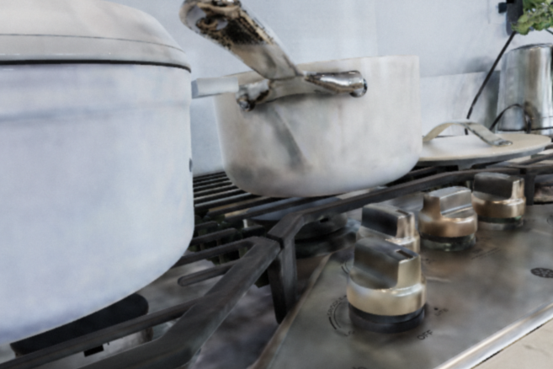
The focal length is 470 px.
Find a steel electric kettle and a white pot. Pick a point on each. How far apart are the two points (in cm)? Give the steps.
Steel electric kettle: pixel (527, 63), depth ≈ 97.8 cm
White pot: pixel (318, 111), depth ≈ 36.7 cm
Gap in the image plane ≈ 51.0 cm
Depth gap = 97.8 - 36.7 = 61.1 cm
Total distance = √(gap in the image plane² + depth gap²) = √(51.0² + 61.1²) = 79.6 cm
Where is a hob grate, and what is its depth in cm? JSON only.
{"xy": [237, 280], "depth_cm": 23.6}
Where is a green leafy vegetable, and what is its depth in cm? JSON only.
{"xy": [545, 14], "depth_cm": 49.7}
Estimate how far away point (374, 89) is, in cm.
37.3
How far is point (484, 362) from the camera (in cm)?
22.2
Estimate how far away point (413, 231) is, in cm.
30.7
